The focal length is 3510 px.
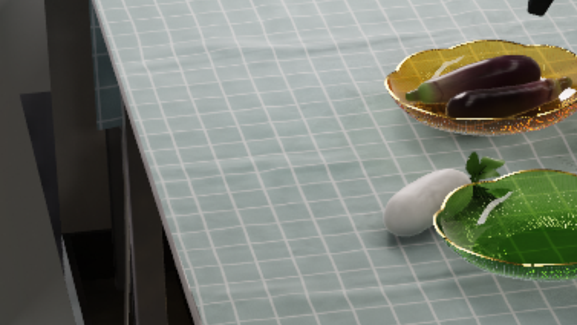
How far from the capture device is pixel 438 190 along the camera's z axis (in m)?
3.83

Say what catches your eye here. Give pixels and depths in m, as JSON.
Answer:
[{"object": "purple eggplant", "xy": [462, 101], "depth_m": 4.059}, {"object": "green plate", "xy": [536, 244], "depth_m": 3.784}]

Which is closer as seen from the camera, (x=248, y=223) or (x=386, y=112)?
(x=248, y=223)

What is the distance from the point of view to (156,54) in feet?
14.28

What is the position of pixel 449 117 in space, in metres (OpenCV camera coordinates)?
(0.184, -0.052, 4.031)

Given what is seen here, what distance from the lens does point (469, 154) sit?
4026 mm

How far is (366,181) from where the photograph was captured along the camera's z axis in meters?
3.97

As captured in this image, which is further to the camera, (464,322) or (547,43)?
(547,43)

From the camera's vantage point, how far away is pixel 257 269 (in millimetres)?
3762

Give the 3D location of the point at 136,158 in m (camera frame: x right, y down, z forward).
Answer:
(-0.201, -0.005, 4.664)

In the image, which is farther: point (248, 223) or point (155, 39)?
point (155, 39)

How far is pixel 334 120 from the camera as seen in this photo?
413.7 centimetres

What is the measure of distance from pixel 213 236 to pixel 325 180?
7.46 inches

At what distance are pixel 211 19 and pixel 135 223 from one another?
14.69 inches

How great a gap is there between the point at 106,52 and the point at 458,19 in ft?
1.73

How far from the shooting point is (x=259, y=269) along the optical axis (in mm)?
3762

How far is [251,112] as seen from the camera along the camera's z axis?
13.672 feet

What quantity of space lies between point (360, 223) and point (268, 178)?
6.55 inches
